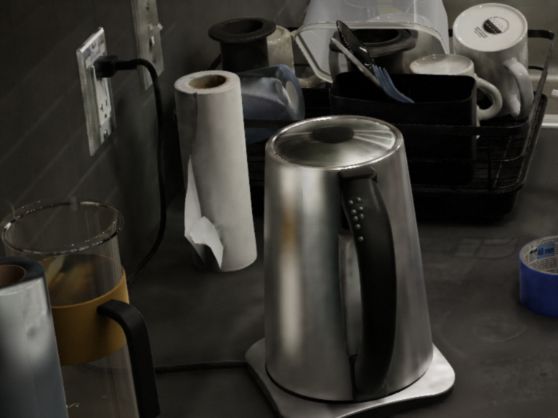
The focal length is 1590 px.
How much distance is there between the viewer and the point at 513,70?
1798mm

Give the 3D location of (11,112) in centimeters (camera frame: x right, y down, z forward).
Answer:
(-23.7, -8.6, 140.1)

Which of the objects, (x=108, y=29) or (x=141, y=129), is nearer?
(x=108, y=29)

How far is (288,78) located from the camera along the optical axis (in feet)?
5.823

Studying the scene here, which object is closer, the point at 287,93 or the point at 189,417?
the point at 189,417

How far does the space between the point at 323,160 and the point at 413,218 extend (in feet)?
0.353

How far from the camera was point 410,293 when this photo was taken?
138.5 cm

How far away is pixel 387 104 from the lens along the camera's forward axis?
167.4 centimetres

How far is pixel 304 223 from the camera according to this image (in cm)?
133.9

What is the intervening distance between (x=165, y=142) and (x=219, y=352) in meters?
0.368

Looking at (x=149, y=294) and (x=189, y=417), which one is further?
(x=149, y=294)

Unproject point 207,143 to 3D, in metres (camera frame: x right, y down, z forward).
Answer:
(-0.073, -0.067, 1.612)

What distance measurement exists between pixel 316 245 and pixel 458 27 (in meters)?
0.578

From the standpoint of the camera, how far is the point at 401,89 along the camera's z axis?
5.649 feet

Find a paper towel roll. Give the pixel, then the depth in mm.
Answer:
(215, 177), 1627 mm

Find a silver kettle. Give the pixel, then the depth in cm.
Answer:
(330, 250), 134.1 cm

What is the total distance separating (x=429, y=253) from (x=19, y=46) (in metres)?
0.509

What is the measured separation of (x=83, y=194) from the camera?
5.173 feet

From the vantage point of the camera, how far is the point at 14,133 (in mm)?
1408
